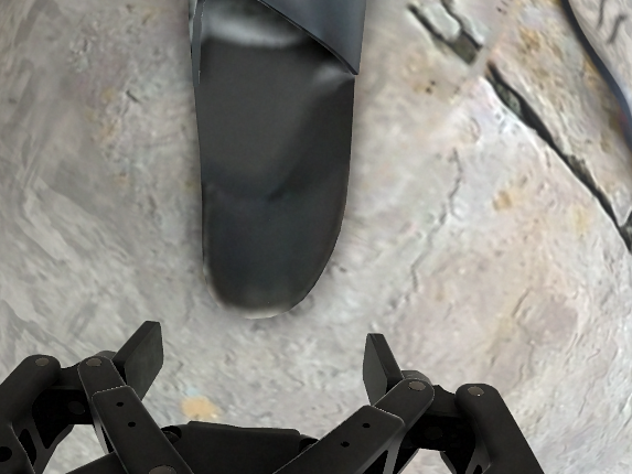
Which one's nearer, the spot at pixel column 158, row 346 or the spot at pixel column 165, row 40?
=> spot at pixel column 158, row 346
Is the black slipper at column 287, row 114 more distant from the camera than 290 millimeters? Yes or no?
=> No.
What is the distance between the camera and the spot at pixel column 250, row 194 in mm? Number only.
=> 212
